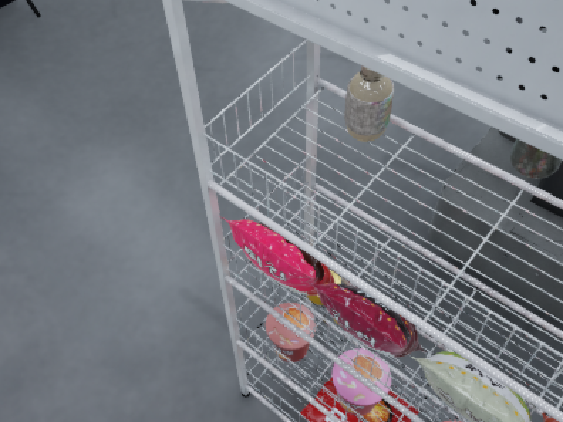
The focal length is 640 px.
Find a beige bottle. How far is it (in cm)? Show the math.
Position in the image: (363, 104)
Endpoints: (345, 104), (390, 112)
Size in pixels = sqrt((390 - 345)^2 + (112 - 104)^2) = 46 px
True size ≈ 6.2 cm
Depth = focal length * true size / size in pixels = 640 * 6.2 / 46 = 86.3 cm
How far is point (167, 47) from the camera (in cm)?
242.6
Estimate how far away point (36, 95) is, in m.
2.326
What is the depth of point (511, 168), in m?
1.609
